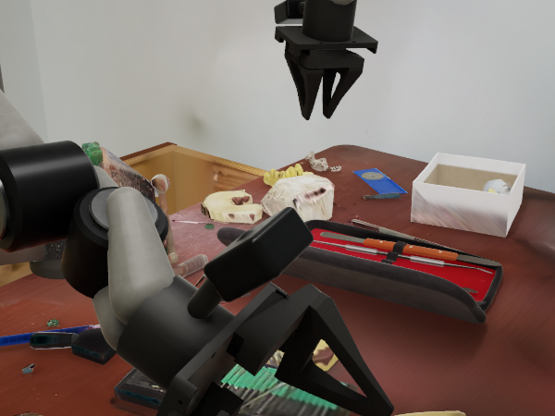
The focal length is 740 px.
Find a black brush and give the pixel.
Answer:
[88, 338]

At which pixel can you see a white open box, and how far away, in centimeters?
[447,194], 72.5 centimeters

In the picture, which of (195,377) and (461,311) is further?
(461,311)

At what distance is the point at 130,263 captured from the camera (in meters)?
0.42

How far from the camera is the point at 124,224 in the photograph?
0.43 m

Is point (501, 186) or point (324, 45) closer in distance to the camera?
point (501, 186)

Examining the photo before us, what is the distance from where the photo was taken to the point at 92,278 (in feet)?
1.49

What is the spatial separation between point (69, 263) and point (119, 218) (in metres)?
0.05

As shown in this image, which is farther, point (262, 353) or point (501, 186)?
point (501, 186)

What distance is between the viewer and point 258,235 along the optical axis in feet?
1.16

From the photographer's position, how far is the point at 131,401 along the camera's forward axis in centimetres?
49.9

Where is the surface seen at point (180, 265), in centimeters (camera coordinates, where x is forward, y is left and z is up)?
(65.2, 8.4, -5.0)

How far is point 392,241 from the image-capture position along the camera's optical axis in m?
0.69

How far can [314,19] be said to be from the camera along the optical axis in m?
0.79

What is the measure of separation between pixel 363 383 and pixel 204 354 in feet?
0.35

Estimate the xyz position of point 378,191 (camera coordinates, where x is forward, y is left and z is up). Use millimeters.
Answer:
(826, -114, 18)

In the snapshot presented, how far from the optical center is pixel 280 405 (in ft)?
1.59

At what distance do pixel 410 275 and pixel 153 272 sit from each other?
19.1 cm

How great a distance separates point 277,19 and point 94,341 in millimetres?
487
